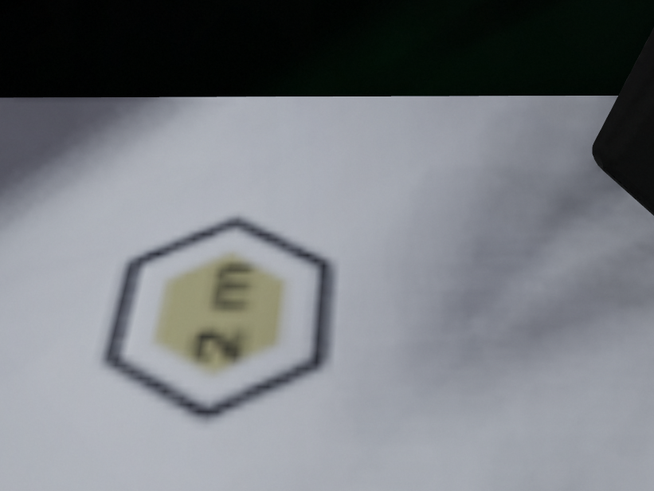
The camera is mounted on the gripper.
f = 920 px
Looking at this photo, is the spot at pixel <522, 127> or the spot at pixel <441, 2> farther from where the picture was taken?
The spot at pixel <441, 2>.
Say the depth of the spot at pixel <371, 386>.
~14.8 centimetres.
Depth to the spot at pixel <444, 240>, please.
~16.6 centimetres.
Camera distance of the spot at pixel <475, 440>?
~14.1 centimetres.
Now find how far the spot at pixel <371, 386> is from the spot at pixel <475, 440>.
~1.9 centimetres.
